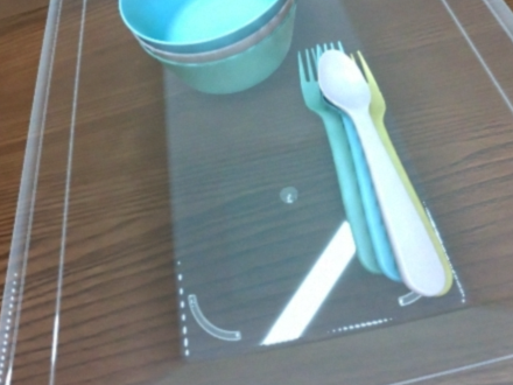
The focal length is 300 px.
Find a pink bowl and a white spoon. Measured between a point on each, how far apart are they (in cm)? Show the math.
Pink bowl: at (206, 58), depth ≈ 18.4 cm
White spoon: at (392, 205), depth ≈ 15.4 cm
Gap across the image ≈ 13.2 cm
Depth gap = 18.4 - 15.4 = 3.0 cm
Straight-line distance = √(gap across the image² + depth gap²) = √(13.2² + 3.0²) = 13.5 cm
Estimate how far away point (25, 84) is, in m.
0.289
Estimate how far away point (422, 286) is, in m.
0.138
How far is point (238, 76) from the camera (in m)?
0.206
